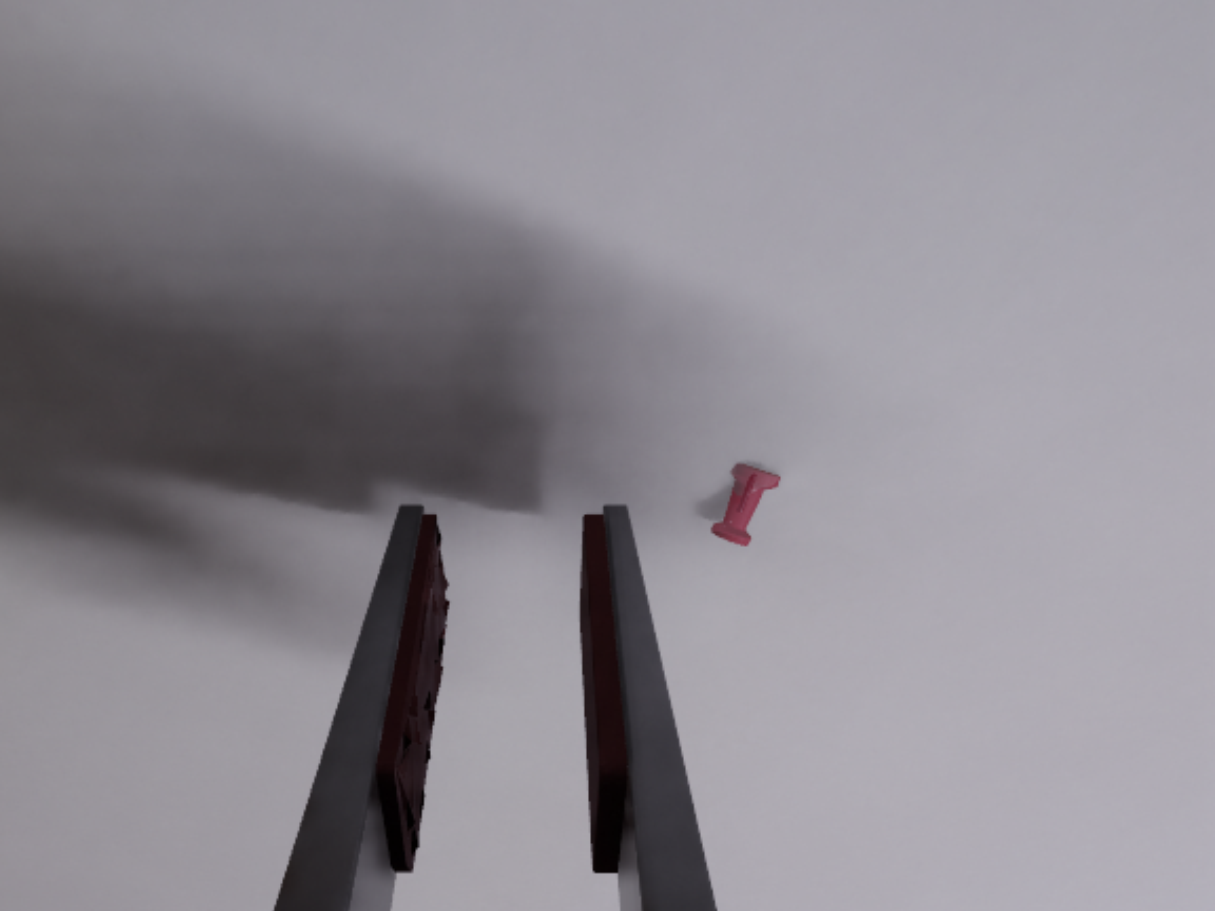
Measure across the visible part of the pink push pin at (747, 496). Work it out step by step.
Real size ≈ 1.3 cm
Edge pixels: (733, 541), (757, 468)
Size in pixels = √((757 - 733)² + (541 - 468)²) = 77 px
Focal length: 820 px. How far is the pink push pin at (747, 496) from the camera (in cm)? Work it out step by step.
Distance = focal length × real size / size in pixels = 820 × 1.3 / 77 = 13.8 cm
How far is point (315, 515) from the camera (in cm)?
14.8
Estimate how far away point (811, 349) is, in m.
0.12
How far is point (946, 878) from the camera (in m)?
0.25
